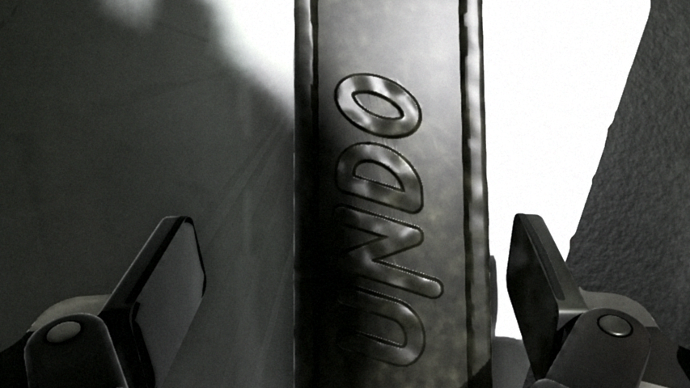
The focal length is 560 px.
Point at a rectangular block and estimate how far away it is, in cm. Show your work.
Pixel: (402, 213)
Edges: (293, 205), (488, 202)
Size in pixels = √((488 - 293)² + (205 - 202)²) = 195 px
True size ≈ 4.9 cm
Distance = focal length · true size / size in pixels = 560 · 4.9 / 195 = 14.1 cm
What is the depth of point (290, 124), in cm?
17.1
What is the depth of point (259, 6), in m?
0.174
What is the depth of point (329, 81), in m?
0.145
